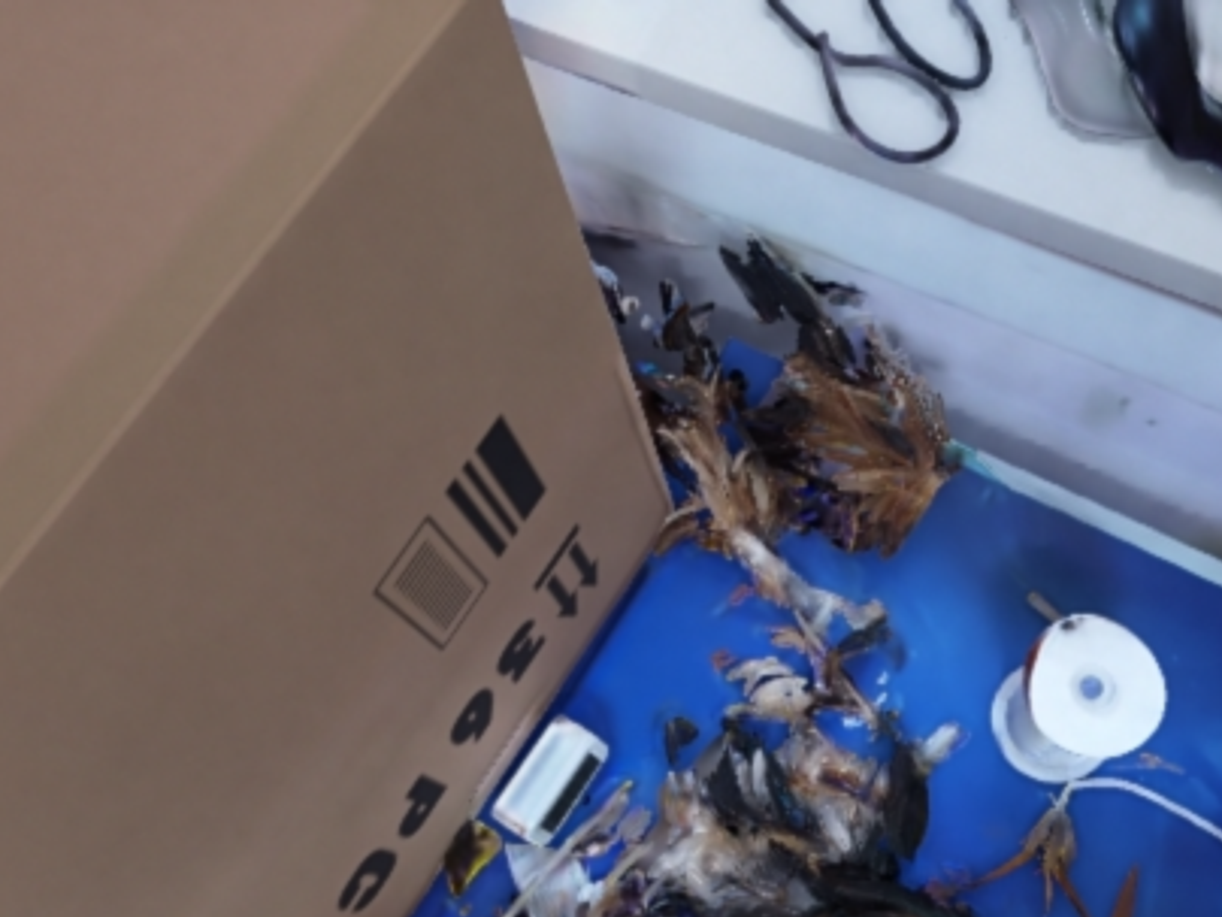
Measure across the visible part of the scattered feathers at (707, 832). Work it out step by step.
Real size ≈ 12.4 cm
Edge pixels: (667, 781), (770, 913)
Apparent size = √((770 - 667)² + (913 - 781)²) = 167 px
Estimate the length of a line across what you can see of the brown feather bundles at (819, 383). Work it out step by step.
Real size ≈ 28.9 cm
Edge pixels: (748, 239), (901, 546)
Apparent size = √((901 - 748)² + (546 - 239)²) = 343 px
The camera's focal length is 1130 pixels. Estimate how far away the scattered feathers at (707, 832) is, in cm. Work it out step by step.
Distance from the camera = focal length · real size / apparent size = 1130 · 12.4 / 167 = 83.9 cm
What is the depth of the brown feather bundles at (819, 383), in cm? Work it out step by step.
Distance from the camera = focal length · real size / apparent size = 1130 · 28.9 / 343 = 95.2 cm
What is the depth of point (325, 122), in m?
0.41
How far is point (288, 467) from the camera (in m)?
0.46
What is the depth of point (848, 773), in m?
0.86
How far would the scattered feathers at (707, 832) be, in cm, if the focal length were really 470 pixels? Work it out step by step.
Distance from the camera = focal length · real size / apparent size = 470 · 12.4 / 167 = 34.9 cm
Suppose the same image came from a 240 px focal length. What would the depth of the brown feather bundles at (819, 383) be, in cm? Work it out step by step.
Distance from the camera = focal length · real size / apparent size = 240 · 28.9 / 343 = 20.2 cm
